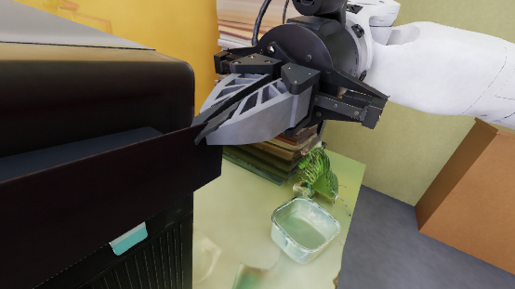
[request] Ignore everything else; how wide is the clear tub @ (296, 216)? Answer in a sentence.
[reply] The clear tub @ (296, 216) measures 0.137 m across.
[request] The clear tub @ (296, 216) is how far from the camera? Answer in a sentence.
[reply] In camera coordinates, the clear tub @ (296, 216) has a depth of 0.582 m.
